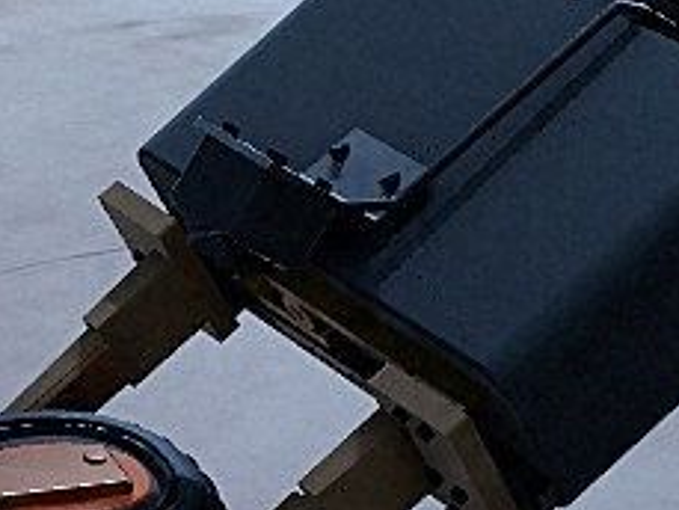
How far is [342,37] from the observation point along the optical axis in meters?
0.579

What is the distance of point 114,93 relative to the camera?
0.957 m

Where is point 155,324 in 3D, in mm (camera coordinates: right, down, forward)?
(-42, 16, 571)

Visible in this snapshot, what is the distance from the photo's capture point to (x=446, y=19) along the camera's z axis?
56.9 cm

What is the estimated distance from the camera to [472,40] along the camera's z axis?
1.839 feet

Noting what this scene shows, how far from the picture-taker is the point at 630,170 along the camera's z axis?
513mm

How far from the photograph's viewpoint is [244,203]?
50.6cm

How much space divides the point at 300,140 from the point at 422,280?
6.0 cm

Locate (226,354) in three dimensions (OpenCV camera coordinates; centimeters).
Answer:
(-3.4, 3.0, 75.2)

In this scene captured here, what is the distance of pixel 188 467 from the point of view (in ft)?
1.734

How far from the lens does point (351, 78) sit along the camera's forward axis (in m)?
0.568

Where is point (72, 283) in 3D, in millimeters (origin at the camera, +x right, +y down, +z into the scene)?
(-84, 9, 788)

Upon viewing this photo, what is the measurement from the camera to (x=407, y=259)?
0.521 metres
